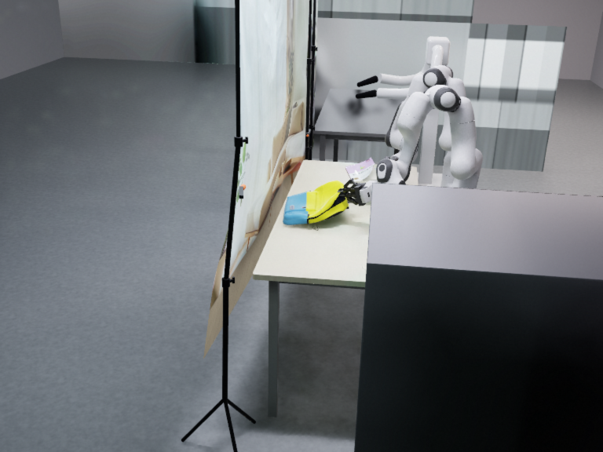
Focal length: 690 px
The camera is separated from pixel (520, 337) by 1.67 m.
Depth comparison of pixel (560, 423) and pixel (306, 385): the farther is pixel (306, 385).
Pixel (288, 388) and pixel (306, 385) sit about 0.09 m from each other.
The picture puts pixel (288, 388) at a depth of 3.31 m.
